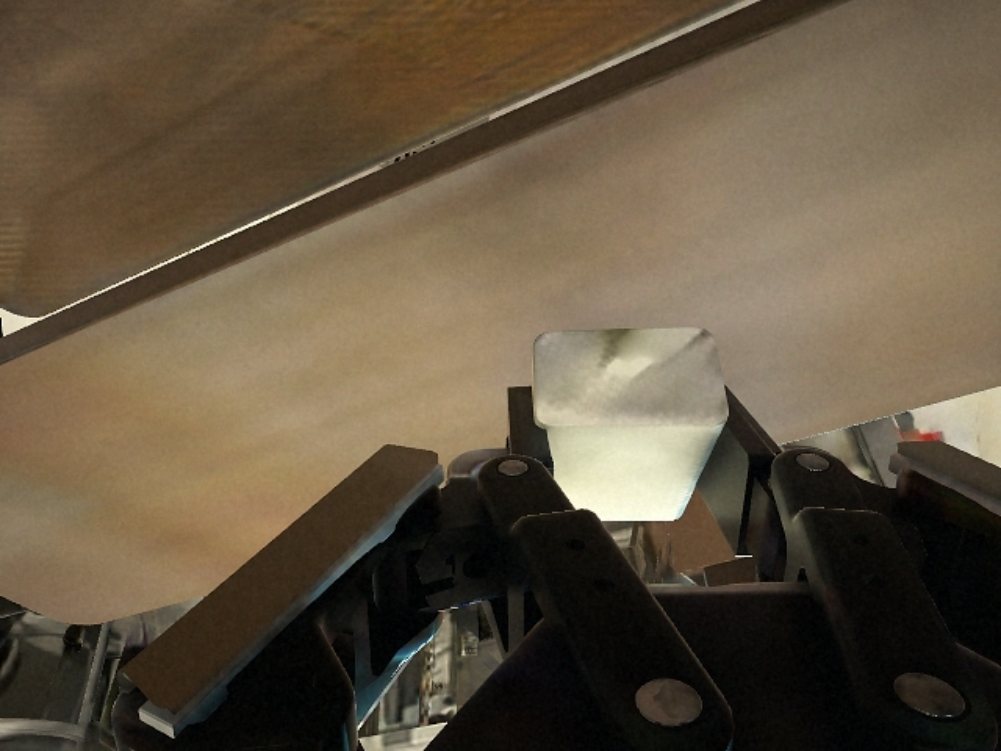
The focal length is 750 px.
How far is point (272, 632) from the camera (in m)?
0.085
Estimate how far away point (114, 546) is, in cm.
30.5
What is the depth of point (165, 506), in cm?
28.3
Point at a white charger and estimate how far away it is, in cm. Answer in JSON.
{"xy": [654, 443], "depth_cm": 15.0}
